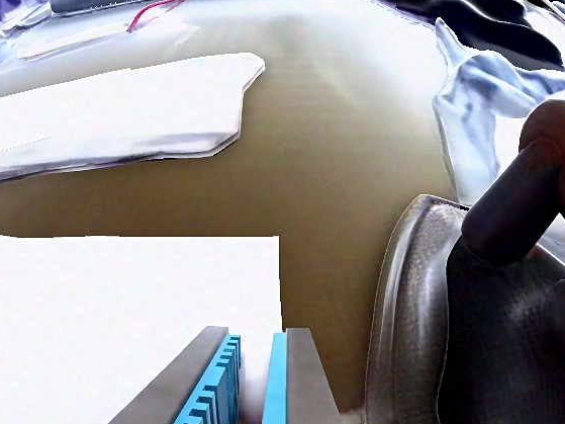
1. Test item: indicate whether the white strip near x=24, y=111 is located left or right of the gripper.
left
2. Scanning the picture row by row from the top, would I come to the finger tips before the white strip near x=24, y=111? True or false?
false
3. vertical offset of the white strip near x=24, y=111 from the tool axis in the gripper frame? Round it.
up: 13cm
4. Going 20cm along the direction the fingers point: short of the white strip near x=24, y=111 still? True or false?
false
